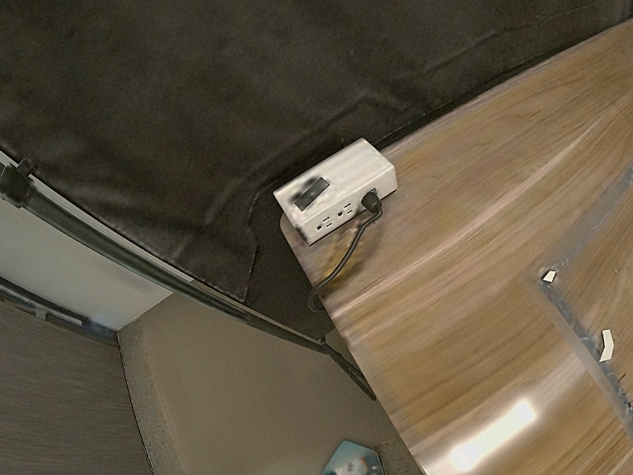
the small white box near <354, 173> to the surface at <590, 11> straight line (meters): 0.760
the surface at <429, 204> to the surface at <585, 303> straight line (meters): 0.229
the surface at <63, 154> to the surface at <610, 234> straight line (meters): 0.599
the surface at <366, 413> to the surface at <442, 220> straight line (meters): 0.934
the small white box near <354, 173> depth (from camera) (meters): 0.374
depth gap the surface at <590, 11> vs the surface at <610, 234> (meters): 0.131
